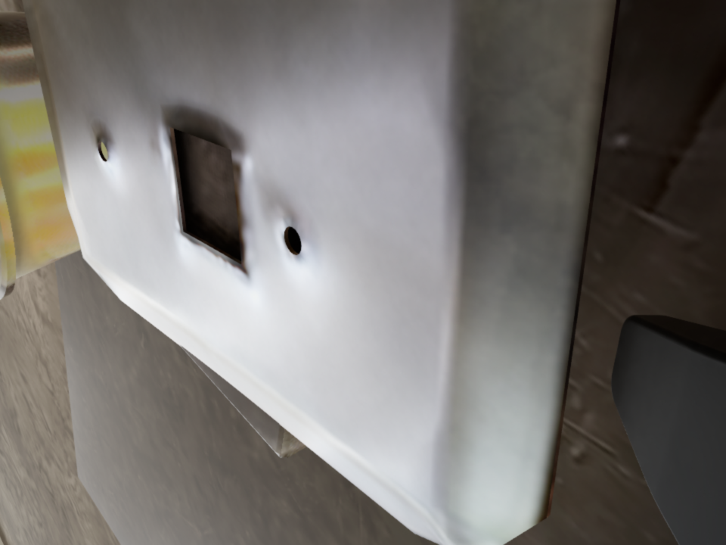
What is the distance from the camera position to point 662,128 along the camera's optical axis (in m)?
0.13

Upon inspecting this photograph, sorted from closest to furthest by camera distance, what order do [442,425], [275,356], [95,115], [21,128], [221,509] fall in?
[442,425] → [275,356] → [95,115] → [21,128] → [221,509]

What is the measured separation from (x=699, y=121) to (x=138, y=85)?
100mm

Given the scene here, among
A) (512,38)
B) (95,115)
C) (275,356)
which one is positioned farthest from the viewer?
(95,115)

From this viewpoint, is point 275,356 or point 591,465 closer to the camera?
point 275,356

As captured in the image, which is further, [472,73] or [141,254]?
[141,254]

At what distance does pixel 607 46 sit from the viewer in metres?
0.06

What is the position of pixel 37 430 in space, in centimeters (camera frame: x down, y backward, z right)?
(19.6, -85.1, -40.4)

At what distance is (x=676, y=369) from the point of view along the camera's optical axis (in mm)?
65

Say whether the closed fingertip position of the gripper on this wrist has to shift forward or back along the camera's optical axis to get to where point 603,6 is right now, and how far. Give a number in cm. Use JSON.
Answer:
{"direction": "back", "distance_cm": 1.8}

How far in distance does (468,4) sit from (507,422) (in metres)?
0.05

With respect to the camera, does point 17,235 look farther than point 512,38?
Yes

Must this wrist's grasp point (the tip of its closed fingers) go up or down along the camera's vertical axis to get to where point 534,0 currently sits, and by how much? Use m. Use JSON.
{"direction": "up", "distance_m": 0.033}

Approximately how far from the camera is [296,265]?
0.10 metres

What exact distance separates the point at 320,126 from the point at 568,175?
0.114ft

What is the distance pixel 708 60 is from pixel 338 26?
0.232 ft

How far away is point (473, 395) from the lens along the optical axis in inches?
3.32

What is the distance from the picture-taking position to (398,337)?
0.09 metres

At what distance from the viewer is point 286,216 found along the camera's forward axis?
0.10 metres

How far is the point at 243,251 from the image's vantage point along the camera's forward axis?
0.377 feet

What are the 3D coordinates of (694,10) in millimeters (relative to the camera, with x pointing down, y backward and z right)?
(-43, -116, 55)

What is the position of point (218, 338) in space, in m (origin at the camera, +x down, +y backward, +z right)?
(0.013, -0.133, -0.028)

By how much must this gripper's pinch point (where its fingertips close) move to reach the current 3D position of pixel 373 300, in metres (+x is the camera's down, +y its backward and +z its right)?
(-0.004, -0.014, 0.016)

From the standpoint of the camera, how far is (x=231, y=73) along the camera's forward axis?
10.2 cm

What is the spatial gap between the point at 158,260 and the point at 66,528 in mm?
917

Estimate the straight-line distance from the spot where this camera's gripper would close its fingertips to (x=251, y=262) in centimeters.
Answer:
3.8

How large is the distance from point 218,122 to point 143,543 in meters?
0.46
